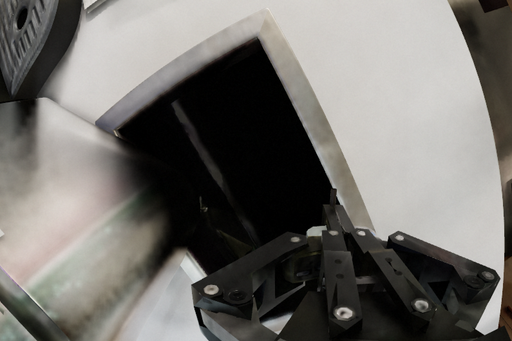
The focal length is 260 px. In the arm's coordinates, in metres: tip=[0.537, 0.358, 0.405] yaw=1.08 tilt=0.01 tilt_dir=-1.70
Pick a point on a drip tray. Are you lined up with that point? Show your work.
Drip tray: at (26, 43)
Spot straight below the gripper: (303, 139)
Offset right in the picture: about -0.276 m
Offset up in the picture: about 0.151 m
Picture right, in the arm's axes = (cos(yaw), sin(yaw)) = (cos(1.08), sin(1.08)) = (0.471, 0.882)
Picture up, in the arm's axes = (-sin(yaw), cos(yaw)) = (-0.882, 0.471)
Move = offset right * picture right + offset up * picture up = -0.276 * (0.471, 0.882) + 0.151 * (-0.882, 0.471) = (-0.263, -0.172) m
Goal = tip + move = (0.537, 0.358) + (-0.263, -0.172) = (0.274, 0.186) m
Distance to move = sqrt((-0.263)^2 + (-0.172)^2) = 0.314 m
Lined up (within 0.02 m)? 0.314 >= 0.02, so no
